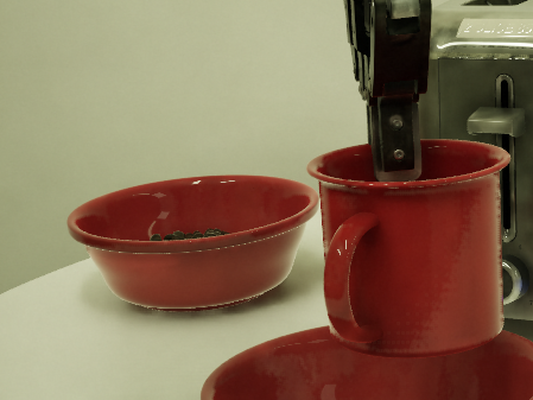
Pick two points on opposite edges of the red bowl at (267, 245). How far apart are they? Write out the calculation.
Actual size ~ 13.7 cm
Opposite edges: (87, 253), (303, 234)
Apparent size = sqrt((303 - 87)**2 + (253 - 234)**2) = 217 px
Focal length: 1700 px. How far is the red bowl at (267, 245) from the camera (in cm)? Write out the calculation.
Distance from the camera = focal length * actual size / apparent size = 1700 * 13.7 / 217 = 107.3 cm
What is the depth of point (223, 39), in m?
1.392
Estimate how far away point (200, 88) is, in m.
1.399
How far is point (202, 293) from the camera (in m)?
1.061
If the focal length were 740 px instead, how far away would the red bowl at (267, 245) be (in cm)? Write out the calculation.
Distance from the camera = focal length * actual size / apparent size = 740 * 13.7 / 217 = 46.7 cm
